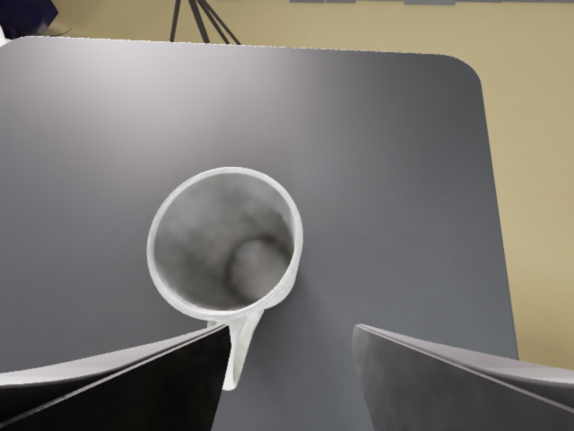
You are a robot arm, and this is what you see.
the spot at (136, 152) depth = 318 millimeters
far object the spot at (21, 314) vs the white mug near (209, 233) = the spot at (21, 314)
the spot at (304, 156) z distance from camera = 301 millimeters
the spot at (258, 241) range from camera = 263 millimeters
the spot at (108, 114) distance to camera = 342 millimeters
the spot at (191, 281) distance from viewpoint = 173 millimeters
